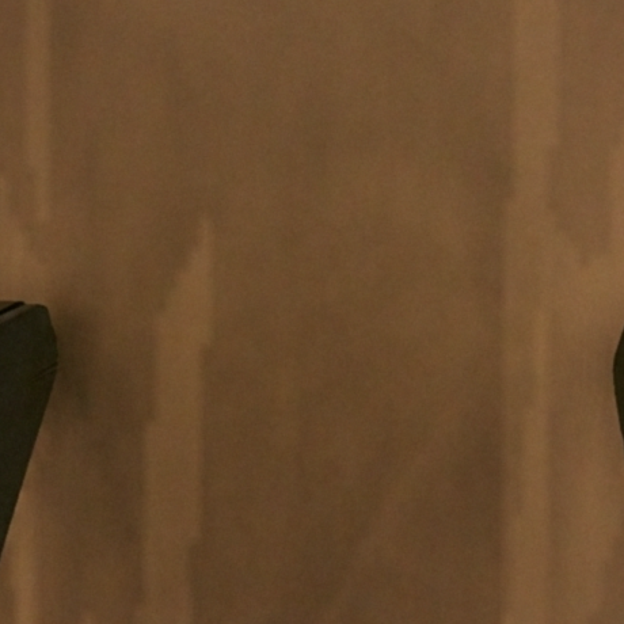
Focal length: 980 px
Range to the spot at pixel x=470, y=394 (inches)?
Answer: 6.3
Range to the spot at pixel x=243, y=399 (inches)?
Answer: 6.2
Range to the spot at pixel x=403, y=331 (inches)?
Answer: 6.1
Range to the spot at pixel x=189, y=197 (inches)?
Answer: 6.0
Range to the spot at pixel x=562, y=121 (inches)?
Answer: 6.1
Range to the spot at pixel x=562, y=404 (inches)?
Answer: 6.5
